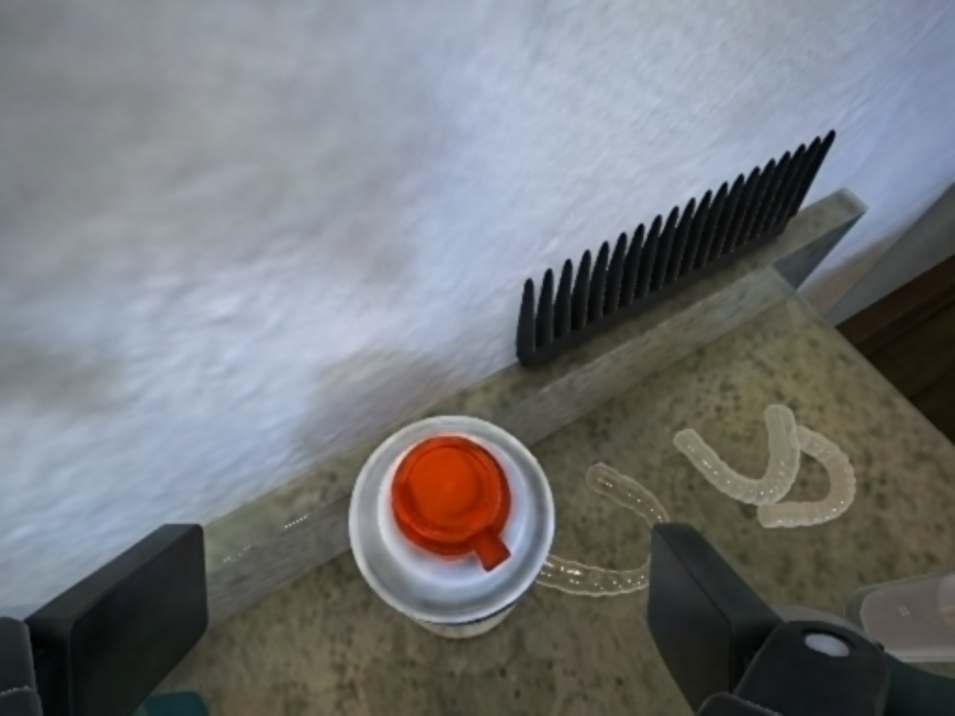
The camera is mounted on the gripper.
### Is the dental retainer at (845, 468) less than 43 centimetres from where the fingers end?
yes

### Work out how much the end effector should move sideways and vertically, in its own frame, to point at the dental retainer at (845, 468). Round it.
right 20 centimetres, down 3 centimetres

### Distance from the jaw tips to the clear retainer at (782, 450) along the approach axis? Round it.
roughly 18 centimetres

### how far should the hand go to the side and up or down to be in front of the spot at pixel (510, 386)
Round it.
right 2 centimetres, up 2 centimetres

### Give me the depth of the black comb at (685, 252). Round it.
roughly 25 centimetres

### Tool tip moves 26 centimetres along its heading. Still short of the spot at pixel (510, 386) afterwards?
no

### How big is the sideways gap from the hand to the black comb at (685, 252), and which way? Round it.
right 10 centimetres

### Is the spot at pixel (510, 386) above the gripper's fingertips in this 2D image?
yes

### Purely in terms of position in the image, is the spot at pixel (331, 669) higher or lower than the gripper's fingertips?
lower

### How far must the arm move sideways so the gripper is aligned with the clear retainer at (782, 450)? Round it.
right 17 centimetres

